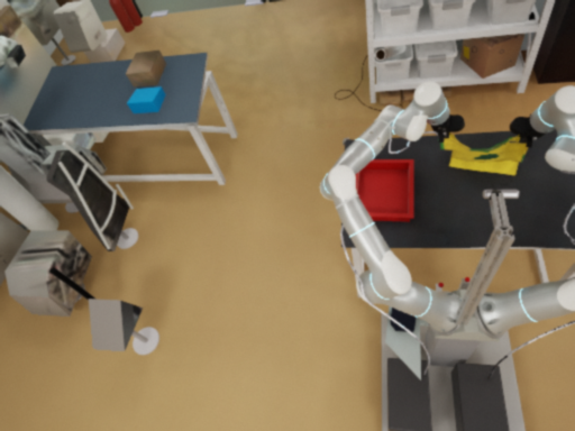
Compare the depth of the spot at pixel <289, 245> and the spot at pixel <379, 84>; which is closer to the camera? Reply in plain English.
Closer: the spot at pixel <289, 245>
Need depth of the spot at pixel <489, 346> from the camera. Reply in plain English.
Looks like 2.13 m.
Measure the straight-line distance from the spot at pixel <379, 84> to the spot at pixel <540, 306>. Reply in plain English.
I get 2.36 m.
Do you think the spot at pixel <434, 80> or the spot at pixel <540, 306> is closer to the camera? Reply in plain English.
Should be the spot at pixel <540, 306>.
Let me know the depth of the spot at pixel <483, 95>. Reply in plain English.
It's roughly 3.24 m from the lens.
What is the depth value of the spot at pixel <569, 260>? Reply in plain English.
Estimated at 2.40 m.
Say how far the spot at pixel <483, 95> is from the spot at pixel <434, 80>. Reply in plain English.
They're about 0.42 m apart.
